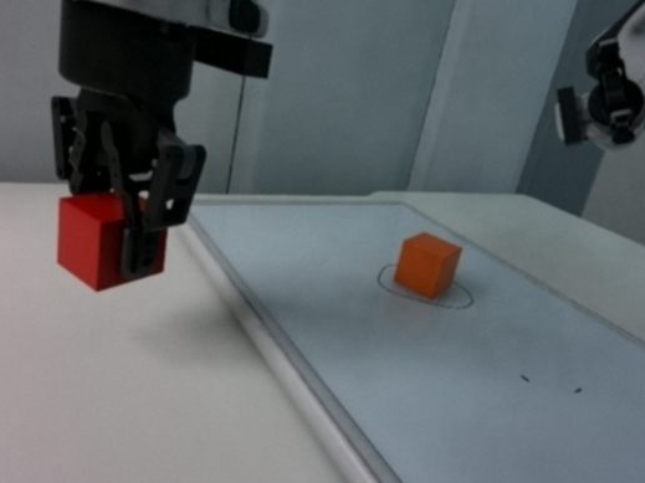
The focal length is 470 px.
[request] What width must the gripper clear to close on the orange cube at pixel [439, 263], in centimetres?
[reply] 6.6 centimeters
